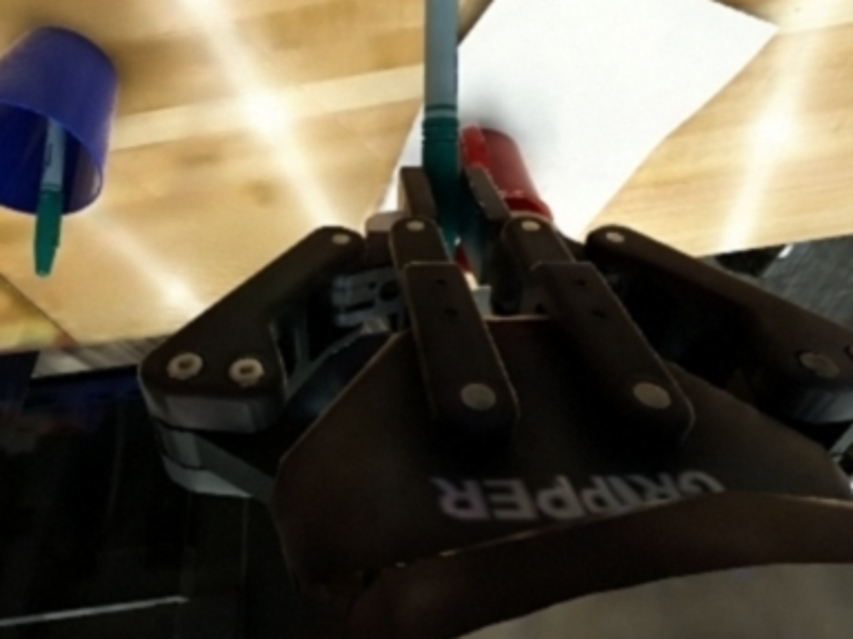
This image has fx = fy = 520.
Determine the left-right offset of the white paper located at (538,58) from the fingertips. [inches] Right by 4.2 inches
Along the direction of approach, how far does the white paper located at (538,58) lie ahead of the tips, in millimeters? 220 millimeters
